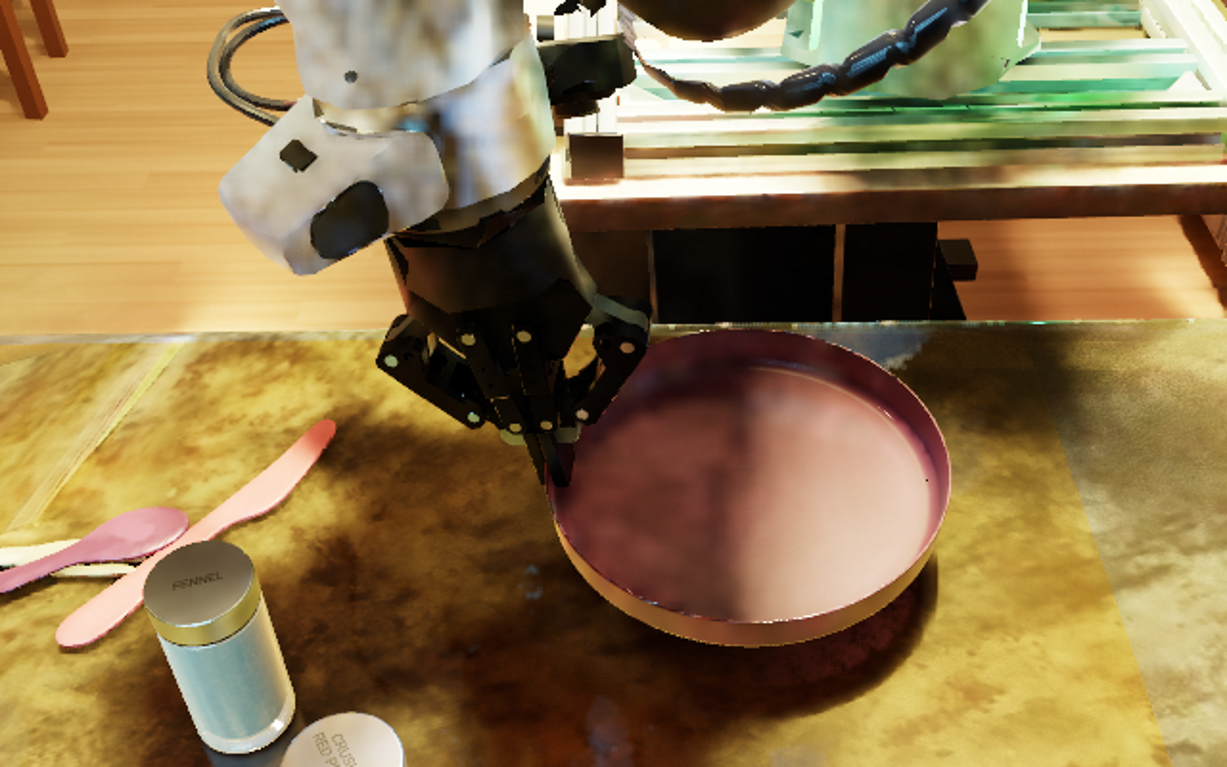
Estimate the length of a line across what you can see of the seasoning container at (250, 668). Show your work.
Actual span ≈ 4.2 cm
Opposite edges: (184, 698), (283, 662)
Span in pixels = √((283 − 184)² + (698 − 662)²) = 105 px
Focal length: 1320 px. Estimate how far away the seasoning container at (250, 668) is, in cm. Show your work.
Distance = focal length × actual span / span in pixels = 1320 × 4.2 / 105 = 52.8 cm
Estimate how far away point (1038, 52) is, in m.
0.988
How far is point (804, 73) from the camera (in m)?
0.376
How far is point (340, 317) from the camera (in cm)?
221.6
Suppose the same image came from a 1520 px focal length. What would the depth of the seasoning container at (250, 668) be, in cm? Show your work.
Distance = focal length × actual span / span in pixels = 1520 × 4.2 / 105 = 60.8 cm
